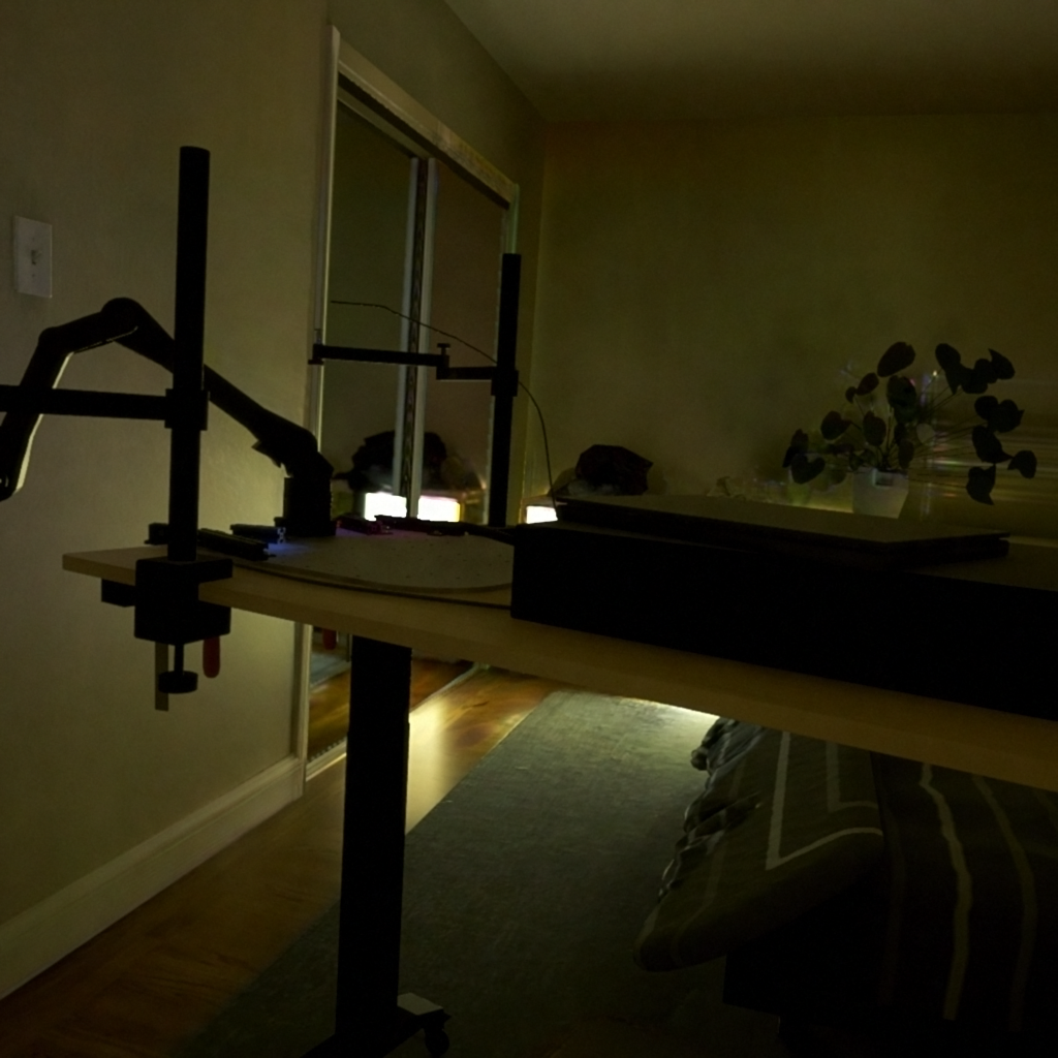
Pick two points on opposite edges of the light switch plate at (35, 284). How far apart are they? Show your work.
Physical size ≈ 12.4 cm
Edges: (33, 220), (33, 294)
Size in the image = 294 − 220 = 74 px
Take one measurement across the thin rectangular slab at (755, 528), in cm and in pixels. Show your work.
Physical size ≈ 38.5 cm
Edges: (556, 505), (995, 557)
Size in the image = √((995 − 556)² + (557 − 505)²) = 442 px
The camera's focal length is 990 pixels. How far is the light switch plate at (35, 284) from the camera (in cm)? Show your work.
Distance from the camera = focal length × physical size ÷ size in the image = 990 × 12.4 ÷ 74 = 165.9 cm
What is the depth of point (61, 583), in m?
1.835
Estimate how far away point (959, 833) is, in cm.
178.6
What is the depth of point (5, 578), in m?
1.707
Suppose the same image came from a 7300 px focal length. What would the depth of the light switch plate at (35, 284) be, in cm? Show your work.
Distance from the camera = focal length × physical size ÷ size in the image = 7300 × 12.4 ÷ 74 = 1223.2 cm
